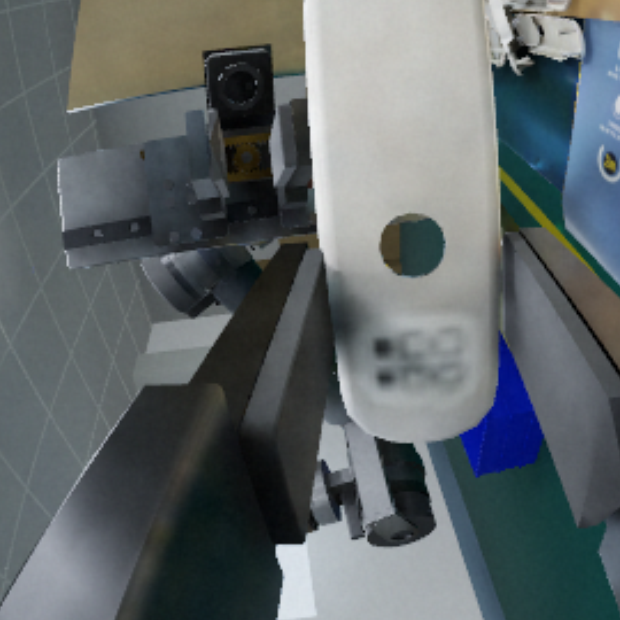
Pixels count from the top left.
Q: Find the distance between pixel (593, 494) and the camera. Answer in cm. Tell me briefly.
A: 3.9 centimeters, roughly.
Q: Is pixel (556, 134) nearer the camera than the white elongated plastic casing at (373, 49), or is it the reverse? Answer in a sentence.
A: That's the white elongated plastic casing at (373, 49).
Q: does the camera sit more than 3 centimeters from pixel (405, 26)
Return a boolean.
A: true
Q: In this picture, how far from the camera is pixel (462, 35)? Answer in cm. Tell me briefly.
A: Around 5.9 centimeters.
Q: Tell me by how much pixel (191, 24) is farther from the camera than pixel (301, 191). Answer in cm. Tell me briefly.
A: Around 25.4 centimeters deeper.
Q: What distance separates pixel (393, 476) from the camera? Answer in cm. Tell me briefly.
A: Roughly 51.0 centimeters from the viewpoint.
